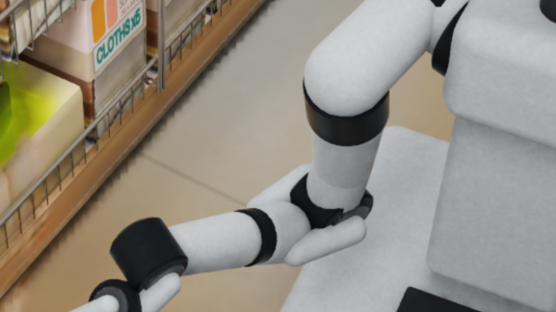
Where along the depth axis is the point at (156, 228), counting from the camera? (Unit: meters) 1.37 m
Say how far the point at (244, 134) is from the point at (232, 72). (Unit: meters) 0.14 m
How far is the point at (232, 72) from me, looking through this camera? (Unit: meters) 2.23 m
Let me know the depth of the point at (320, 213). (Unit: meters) 1.54 m
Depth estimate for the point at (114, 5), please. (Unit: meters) 1.80 m
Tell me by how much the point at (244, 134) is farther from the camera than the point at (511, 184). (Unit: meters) 0.68 m
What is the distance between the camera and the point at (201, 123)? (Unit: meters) 2.14 m
